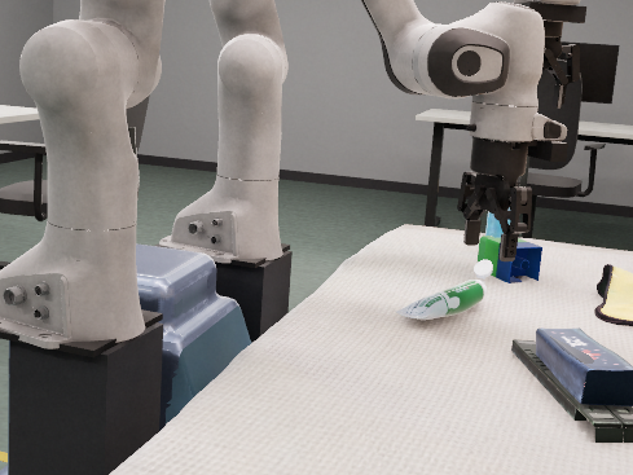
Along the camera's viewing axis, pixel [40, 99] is 98.5 cm out.
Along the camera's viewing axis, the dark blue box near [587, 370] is 96.7 cm out.
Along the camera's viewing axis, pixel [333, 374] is 104.7 cm out.
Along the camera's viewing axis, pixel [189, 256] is 143.8 cm out.
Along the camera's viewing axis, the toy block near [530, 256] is 157.9 cm out.
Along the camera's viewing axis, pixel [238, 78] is 143.1 cm out.
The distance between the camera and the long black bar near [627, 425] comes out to 92.9 cm.
